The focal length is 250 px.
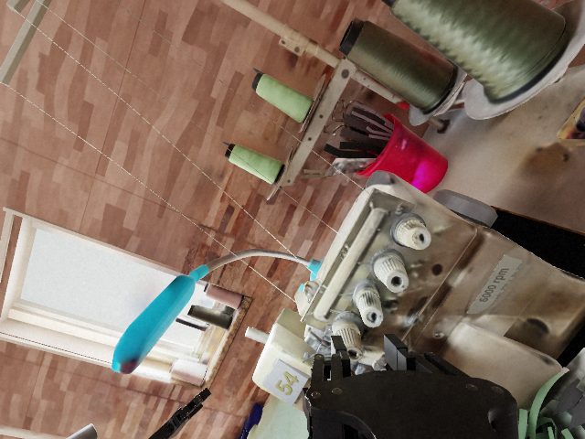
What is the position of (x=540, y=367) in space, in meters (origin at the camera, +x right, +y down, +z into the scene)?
(0.208, 0.124, 0.209)

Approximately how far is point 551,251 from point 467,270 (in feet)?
0.50

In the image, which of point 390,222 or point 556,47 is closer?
point 390,222

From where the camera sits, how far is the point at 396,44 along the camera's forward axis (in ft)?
1.15

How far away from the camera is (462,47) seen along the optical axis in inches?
10.11

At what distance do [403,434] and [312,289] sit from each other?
0.581ft

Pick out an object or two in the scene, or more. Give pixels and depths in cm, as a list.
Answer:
- pale pink thread spool (181, 366): 75.1 cm
- large olive thread cone (387, 48): 35.1 cm
- dark blue strip (248, 426): 76.8 cm
- cream thread stand (461, 97): 35.0 cm

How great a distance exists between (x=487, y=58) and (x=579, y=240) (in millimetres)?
211

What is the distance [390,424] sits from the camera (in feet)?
0.30

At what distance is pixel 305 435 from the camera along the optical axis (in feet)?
1.60

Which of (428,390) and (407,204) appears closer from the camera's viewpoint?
(428,390)

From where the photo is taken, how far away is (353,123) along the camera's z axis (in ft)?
1.54

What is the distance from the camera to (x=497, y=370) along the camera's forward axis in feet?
0.69

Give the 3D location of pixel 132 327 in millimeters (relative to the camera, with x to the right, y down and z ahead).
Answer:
(-91, 62, 142)

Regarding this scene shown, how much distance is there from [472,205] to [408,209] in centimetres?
9.8

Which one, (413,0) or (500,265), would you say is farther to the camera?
(413,0)

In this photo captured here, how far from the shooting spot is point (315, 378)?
12.9 centimetres

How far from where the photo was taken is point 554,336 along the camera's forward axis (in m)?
0.23
